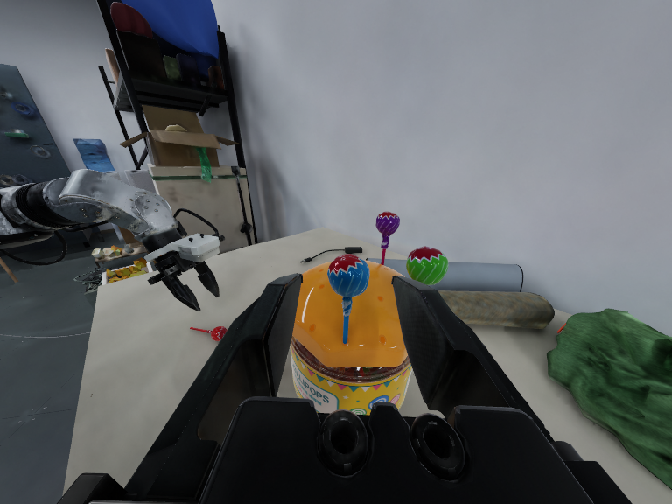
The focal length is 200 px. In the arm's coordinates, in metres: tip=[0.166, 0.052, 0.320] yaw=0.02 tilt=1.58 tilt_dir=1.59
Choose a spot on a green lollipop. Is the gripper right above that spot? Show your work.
Green lollipop: at (425, 259)
Going straight down, the gripper lands at: (335, 489)
Offset right in the image ≈ 0.054 m
Offset up in the image ≈ 0.031 m
Image right, in the arm's axes = (cos(yaw), sin(yaw)) = (cos(0.02), sin(0.02)) = (1.000, 0.020)
Image up, in the arm's axes = (-sin(yaw), cos(yaw)) = (-0.020, 1.000)
Move = offset right × image right + offset up × image up = 0.054 × (1.000, 0.020) + 0.031 × (-0.020, 1.000) = (0.053, 0.032) m
Target = tip + move = (0.166, 0.052) + (0.053, 0.032) = (0.219, 0.084) m
Distance to move = √(0.053² + 0.032²) = 0.062 m
Lined up (within 0.02 m)? 0.062 ≥ 0.02, so no
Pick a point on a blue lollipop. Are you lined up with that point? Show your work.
Blue lollipop: at (351, 267)
Going straight down, the gripper lands at: (335, 489)
Offset right in the image ≈ 0.003 m
Offset up in the image ≈ 0.015 m
Image right, in the arm's axes = (cos(yaw), sin(yaw)) = (cos(0.02), sin(0.02)) = (1.000, 0.020)
Image up, in the arm's axes = (-sin(yaw), cos(yaw)) = (-0.020, 1.000)
Move = offset right × image right + offset up × image up = 0.003 × (1.000, 0.020) + 0.015 × (-0.020, 1.000) = (0.003, 0.015) m
Target = tip + move = (0.166, 0.052) + (0.003, 0.015) = (0.169, 0.067) m
Distance to move = √(0.003² + 0.015²) = 0.015 m
Lined up (within 0.02 m)? 0.015 < 0.02, so yes
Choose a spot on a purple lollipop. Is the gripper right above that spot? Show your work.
Purple lollipop: at (385, 222)
Going straight down, the gripper lands at: (335, 489)
Offset right in the image ≈ 0.048 m
Offset up in the image ≈ 0.130 m
Image right, in the arm's axes = (cos(yaw), sin(yaw)) = (cos(0.02), sin(0.02)) = (1.000, 0.020)
Image up, in the arm's axes = (-sin(yaw), cos(yaw)) = (-0.020, 1.000)
Move = offset right × image right + offset up × image up = 0.048 × (1.000, 0.020) + 0.130 × (-0.020, 1.000) = (0.045, 0.131) m
Target = tip + move = (0.166, 0.052) + (0.045, 0.131) = (0.211, 0.183) m
Distance to move = √(0.045² + 0.131²) = 0.139 m
Lined up (within 0.02 m)? 0.139 ≥ 0.02, so no
